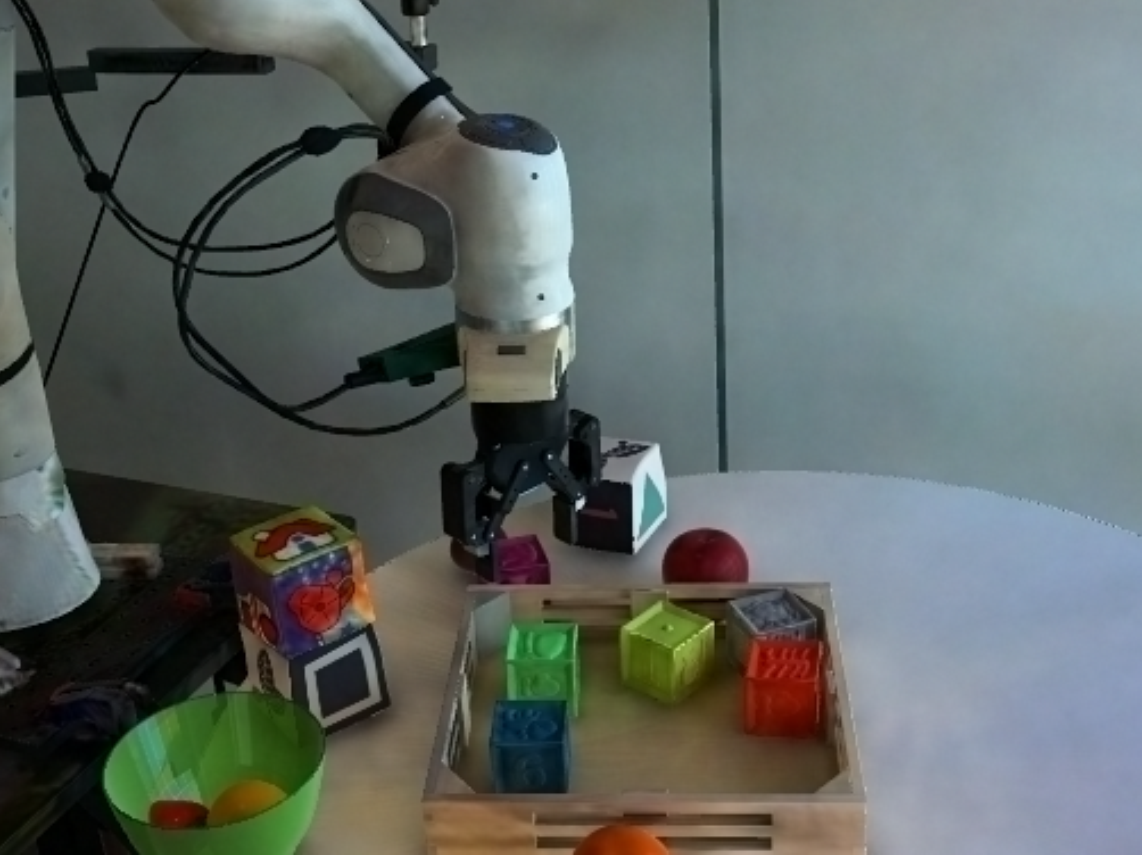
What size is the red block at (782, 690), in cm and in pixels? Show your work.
Real size ≈ 7.3 cm
Edge pixels: (782, 639), (782, 736)
Apparent size = 736 - 639 = 97 px
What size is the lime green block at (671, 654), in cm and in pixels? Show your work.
Real size ≈ 8.5 cm
Edge pixels: (621, 634), (714, 672)
Apparent size = √((714 - 621)² + (672 - 634)²) = 100 px
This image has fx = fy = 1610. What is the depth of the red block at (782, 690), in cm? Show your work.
Distance = focal length · real size / apparent size = 1610 · 7.3 / 97 = 121.2 cm
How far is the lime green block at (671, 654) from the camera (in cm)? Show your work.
Distance = focal length · real size / apparent size = 1610 · 8.5 / 100 = 136.8 cm
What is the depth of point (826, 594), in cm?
130.8
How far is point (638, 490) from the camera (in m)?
1.467
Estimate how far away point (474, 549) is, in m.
1.225
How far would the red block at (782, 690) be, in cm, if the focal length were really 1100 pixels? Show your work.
Distance = focal length · real size / apparent size = 1100 · 7.3 / 97 = 82.8 cm
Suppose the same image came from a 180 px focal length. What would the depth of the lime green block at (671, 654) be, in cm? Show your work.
Distance = focal length · real size / apparent size = 180 · 8.5 / 100 = 15.3 cm
